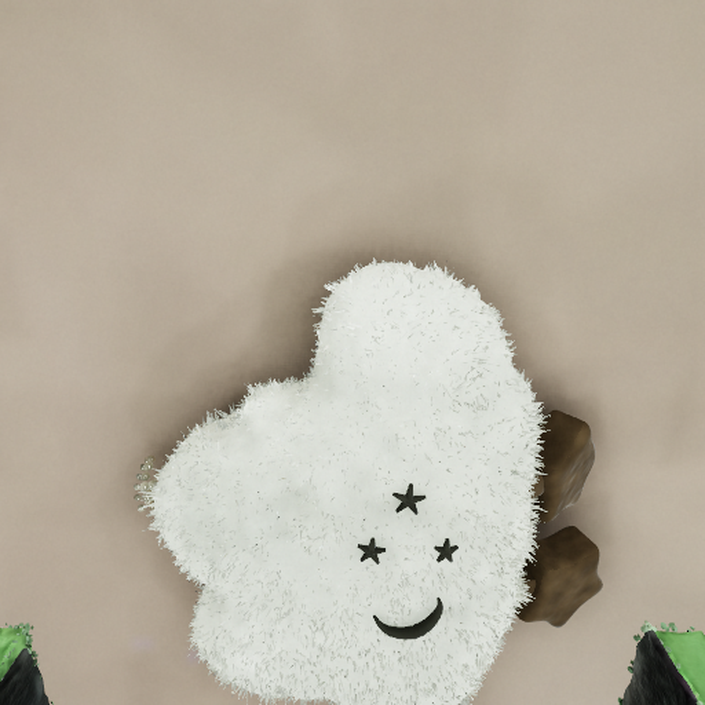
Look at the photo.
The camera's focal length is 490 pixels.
What's the depth to the point at 159,247? Answer: About 0.098 meters
How do the point at 616,266 and the point at 636,613 compare, which is closer to the camera? Answer: The point at 616,266
Distance from the point at 647,478 to the point at 408,254? Answer: About 0.079 meters
distance from the point at 351,185 to the point at 522,164? Answer: About 0.032 meters
What depth does the camera see the point at 351,185 at? Answer: About 0.093 meters
what depth is the point at 522,164 at Answer: About 0.092 meters
From the viewpoint of this shot, is the point at 647,478 under 0.05 meters away? (yes/no) Answer: No
What's the straight distance from the point at 159,247 over to the point at 636,613? Answer: About 0.150 meters
